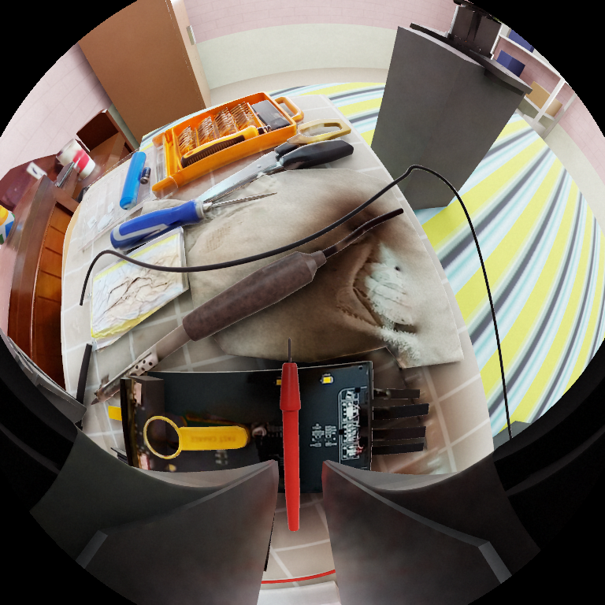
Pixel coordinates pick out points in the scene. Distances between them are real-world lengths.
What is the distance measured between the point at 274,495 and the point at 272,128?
24.8 centimetres

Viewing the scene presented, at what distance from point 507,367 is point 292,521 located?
468 millimetres

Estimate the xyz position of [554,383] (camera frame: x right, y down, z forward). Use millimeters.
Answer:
(595, 190, 305)

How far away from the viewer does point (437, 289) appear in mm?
131

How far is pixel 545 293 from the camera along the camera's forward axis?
36.1 cm

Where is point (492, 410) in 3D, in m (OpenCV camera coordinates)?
(0.352, 0.199, 0.308)

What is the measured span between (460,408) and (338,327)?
0.342ft

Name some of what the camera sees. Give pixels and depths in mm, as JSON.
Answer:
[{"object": "scissors", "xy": [322, 144], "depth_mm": 166}, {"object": "soldering iron", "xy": [259, 289], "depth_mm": 124}, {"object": "blue screwdriver", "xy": [130, 230], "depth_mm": 139}, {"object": "red test probe", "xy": [287, 391], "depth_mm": 107}]

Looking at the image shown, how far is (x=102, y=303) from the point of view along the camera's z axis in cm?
13.7

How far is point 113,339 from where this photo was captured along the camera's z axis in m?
0.136

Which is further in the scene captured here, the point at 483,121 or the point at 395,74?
the point at 395,74

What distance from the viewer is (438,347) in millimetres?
127

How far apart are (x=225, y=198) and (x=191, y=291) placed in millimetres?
75

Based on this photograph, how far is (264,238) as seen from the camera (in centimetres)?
15.1

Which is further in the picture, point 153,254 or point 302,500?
point 153,254

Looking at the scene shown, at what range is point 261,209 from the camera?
15.7 cm

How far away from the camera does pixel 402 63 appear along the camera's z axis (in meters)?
0.190

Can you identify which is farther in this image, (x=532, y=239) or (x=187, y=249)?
(x=532, y=239)
